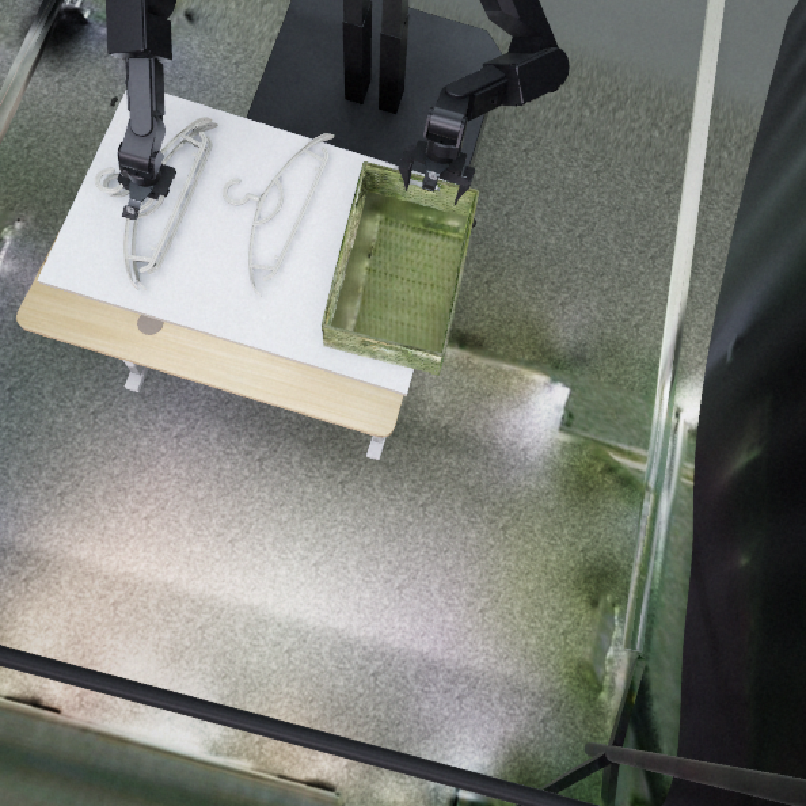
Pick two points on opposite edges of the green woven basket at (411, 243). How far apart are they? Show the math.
True span ≈ 26.2 cm
Opposite edges: (339, 253), (461, 283)
Span in pixels = √((461 - 339)² + (283 - 253)²) = 126 px
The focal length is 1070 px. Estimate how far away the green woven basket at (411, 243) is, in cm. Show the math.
Depth = focal length × true span / span in pixels = 1070 × 26.2 / 126 = 222.5 cm
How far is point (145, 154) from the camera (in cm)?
208.7
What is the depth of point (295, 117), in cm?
286.9
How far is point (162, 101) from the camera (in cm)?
211.7
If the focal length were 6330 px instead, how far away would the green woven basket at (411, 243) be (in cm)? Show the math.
Depth = focal length × true span / span in pixels = 6330 × 26.2 / 126 = 1316.2 cm
